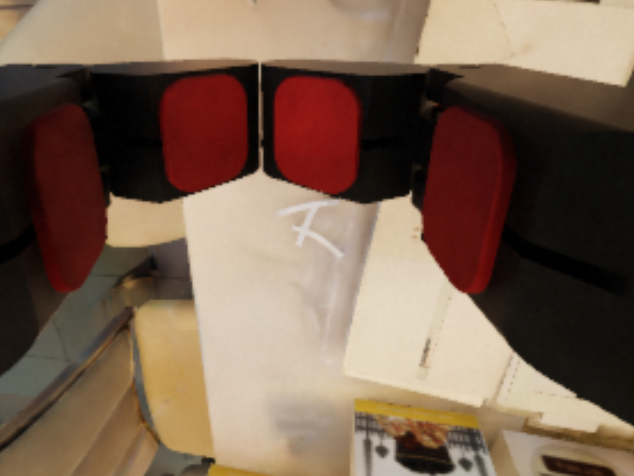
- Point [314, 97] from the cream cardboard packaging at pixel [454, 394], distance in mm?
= 276
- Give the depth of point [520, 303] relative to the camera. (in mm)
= 70
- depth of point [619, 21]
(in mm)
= 186
